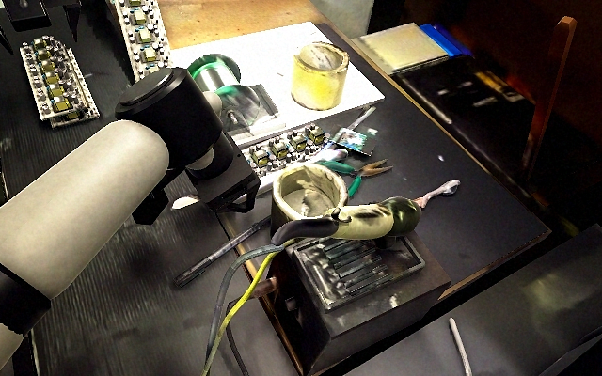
Need the farther of the beige round cup located at column 327, row 185 and the white circuit board strip located at column 50, row 76 from the camera. Tell me briefly.

The white circuit board strip.

The dark grey cord located at column 250, row 255 and pixel column 475, row 69: how much farther off is the second one? Answer in a sentence.

Depth difference is 837 mm.

Quick one: depth of pixel column 380, row 350? Answer in a sentence.

That's 1222 mm.

Please tell me the depth of the small circuit board located at column 365, row 146 as seen from the camera. Tell me briefly.

Depth: 642 mm.

So how far away from us is the yellow-green black lumpy rod located at column 376, row 226 in this picture? Tell me briefly.

Roughly 345 mm from the viewpoint.

